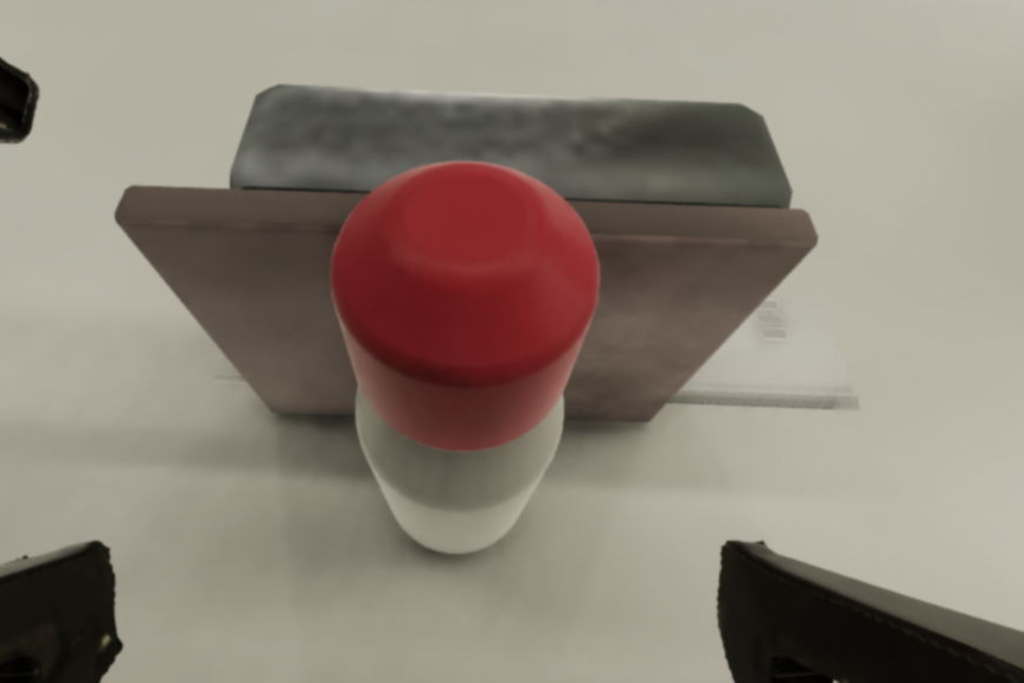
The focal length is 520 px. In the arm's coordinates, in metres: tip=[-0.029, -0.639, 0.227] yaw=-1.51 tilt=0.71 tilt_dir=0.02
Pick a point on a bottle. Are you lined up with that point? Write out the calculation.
Bottle: pixel (472, 372)
Going straight down, the gripper lands at: (439, 616)
Gap right in the picture ~ 0.008 m
Gap up in the picture ~ 0.030 m
Picture right, in the arm's axes = (cos(yaw), sin(yaw)) = (cos(-1.51), sin(-1.51)) = (0.061, -0.998)
Picture up, in the arm's axes = (-sin(yaw), cos(yaw)) = (0.998, 0.061)
Move = gap right * picture right + gap up * picture up = 0.008 * (0.061, -0.998) + 0.030 * (0.998, 0.061) = (0.030, -0.006) m
Goal = tip + move = (-0.029, -0.639) + (0.030, -0.006) = (0.001, -0.645) m
Distance to move = sqrt(0.030**2 + (-0.006)**2) = 0.031 m
Lined up (within 0.02 m)? 0.031 >= 0.02, so no
